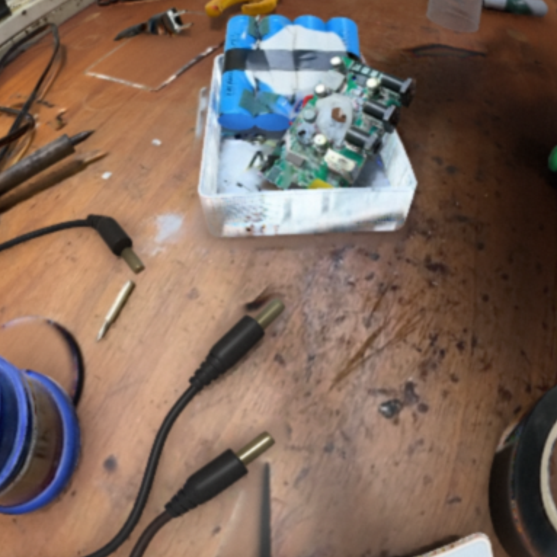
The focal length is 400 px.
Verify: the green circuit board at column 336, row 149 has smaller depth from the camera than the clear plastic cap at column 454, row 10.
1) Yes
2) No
1
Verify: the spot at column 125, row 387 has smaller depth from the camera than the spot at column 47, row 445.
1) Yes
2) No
2
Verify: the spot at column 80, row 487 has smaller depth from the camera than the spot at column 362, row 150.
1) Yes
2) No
1
